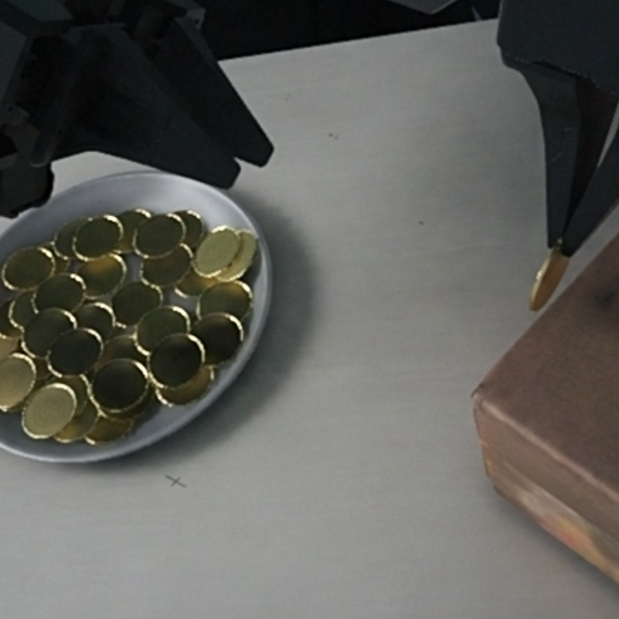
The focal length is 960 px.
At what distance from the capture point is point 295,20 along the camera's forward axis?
74.8cm

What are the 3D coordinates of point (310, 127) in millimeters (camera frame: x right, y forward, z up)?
(0, 619, 116)

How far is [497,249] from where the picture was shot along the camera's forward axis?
1.760 feet

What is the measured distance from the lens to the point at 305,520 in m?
0.471

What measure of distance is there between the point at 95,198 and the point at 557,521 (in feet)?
1.154

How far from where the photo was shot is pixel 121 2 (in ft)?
2.676

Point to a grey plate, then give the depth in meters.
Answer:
[88, 194], 0.609 meters

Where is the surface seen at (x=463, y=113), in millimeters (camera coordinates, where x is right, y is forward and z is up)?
(94, 597, 119)

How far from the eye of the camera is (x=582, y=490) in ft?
1.169

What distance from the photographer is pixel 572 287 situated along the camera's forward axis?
0.389m

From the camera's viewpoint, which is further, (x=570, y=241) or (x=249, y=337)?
(x=249, y=337)

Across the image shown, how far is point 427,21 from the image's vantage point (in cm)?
84.6

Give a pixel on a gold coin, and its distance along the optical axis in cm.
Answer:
(539,298), 36.5 cm

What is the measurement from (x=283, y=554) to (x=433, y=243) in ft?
0.644

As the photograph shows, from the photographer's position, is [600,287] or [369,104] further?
[369,104]

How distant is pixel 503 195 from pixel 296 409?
0.569 ft

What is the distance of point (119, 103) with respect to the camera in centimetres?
37.9

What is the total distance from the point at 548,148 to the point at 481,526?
194 mm

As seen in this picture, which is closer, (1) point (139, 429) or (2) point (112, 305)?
(1) point (139, 429)
